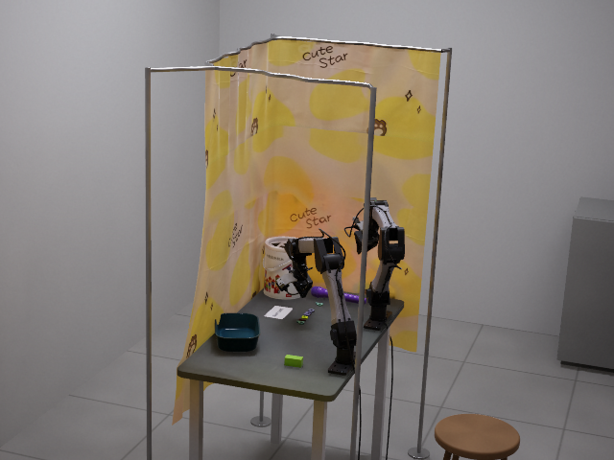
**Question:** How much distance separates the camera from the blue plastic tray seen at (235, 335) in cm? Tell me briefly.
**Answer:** I'd estimate 409 cm.

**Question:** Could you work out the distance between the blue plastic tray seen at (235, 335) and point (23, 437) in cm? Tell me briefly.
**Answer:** About 133 cm, straight-line.

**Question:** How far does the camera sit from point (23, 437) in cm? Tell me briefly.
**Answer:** Its depth is about 479 cm.

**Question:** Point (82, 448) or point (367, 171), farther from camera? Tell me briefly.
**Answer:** It would be point (82, 448).

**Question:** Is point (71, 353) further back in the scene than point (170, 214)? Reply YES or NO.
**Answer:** NO

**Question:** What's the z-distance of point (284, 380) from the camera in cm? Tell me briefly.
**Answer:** About 372 cm.

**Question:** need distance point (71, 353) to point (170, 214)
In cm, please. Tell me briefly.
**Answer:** About 117 cm.

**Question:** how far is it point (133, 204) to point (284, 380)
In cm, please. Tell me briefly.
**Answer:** They're about 218 cm apart.

